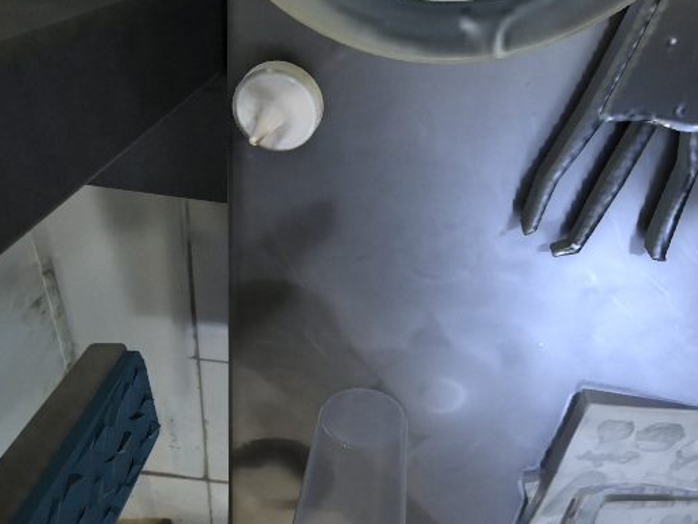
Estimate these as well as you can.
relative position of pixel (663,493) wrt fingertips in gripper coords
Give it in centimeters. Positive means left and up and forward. -18.0, -30.5, +20.8
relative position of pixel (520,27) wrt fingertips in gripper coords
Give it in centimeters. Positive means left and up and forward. -1.3, +5.4, +2.5
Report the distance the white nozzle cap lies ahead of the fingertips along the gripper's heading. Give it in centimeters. 18.1
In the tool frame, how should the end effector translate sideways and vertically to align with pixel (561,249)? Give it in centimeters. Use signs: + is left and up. -7.7, -9.0
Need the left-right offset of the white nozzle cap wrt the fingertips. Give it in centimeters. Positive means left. +7.0
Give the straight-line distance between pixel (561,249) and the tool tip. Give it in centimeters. 22.8
